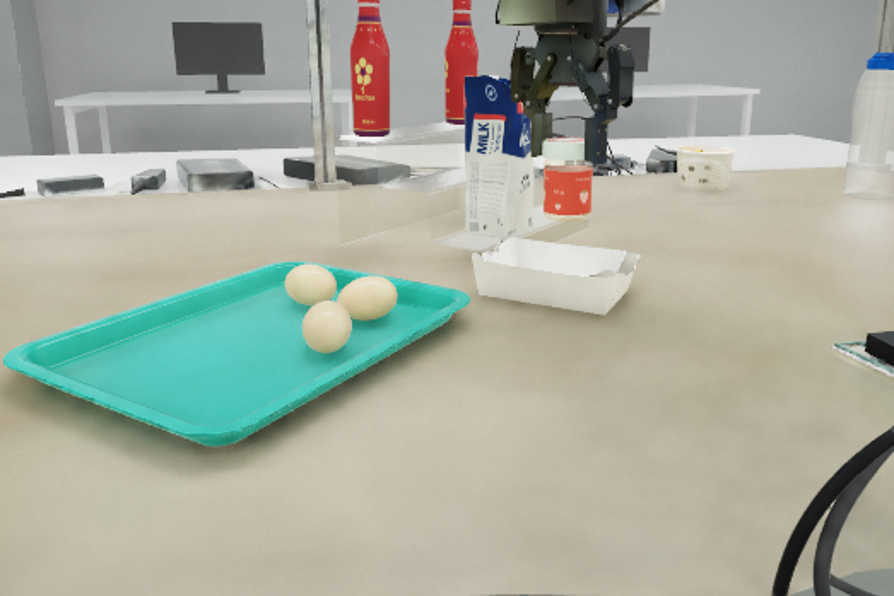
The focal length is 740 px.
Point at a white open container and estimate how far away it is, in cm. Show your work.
Location: (607, 292)
Edge pixels: (476, 283), (629, 283)
Apparent size = 629 - 476 = 153 px
Physical size ≈ 16.2 cm
Distance = focal length · physical size / apparent size = 740 · 16.2 / 153 = 78.4 cm
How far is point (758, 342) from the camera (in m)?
0.677
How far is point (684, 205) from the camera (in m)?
1.272
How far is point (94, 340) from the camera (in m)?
0.645
